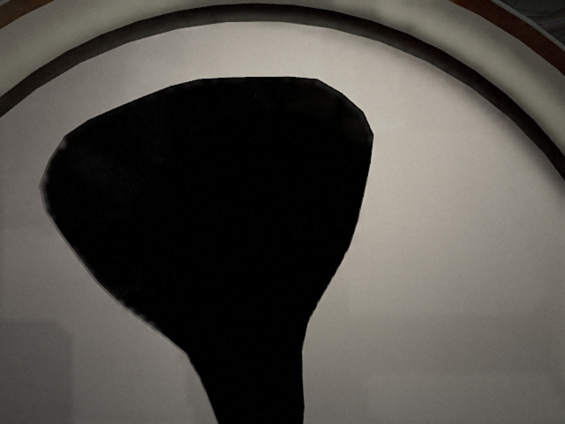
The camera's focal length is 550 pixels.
the spot at (234, 33) range from camera (centimeters) = 3
nearer of the spot at (258, 412) and the spot at (138, 259) = spot at (258, 412)
the spot at (336, 191) distance to camera (centimeters) = 14
the spot at (327, 236) → the spot at (194, 299) length (centimeters) = 4
